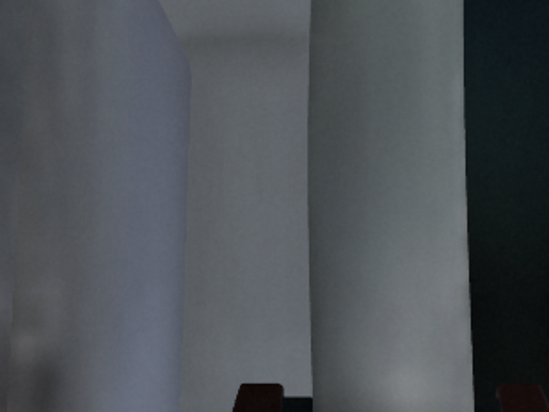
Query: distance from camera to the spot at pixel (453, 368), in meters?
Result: 0.123 meters.
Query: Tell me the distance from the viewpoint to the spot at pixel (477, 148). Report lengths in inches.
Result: 9.3 inches.
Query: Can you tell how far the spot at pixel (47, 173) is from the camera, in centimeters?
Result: 14.2 centimeters.
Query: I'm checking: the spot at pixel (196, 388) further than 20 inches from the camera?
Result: No.
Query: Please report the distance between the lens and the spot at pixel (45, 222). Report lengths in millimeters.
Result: 141 millimeters.
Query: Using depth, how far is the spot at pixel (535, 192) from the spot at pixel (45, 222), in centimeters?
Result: 11.6 centimeters.
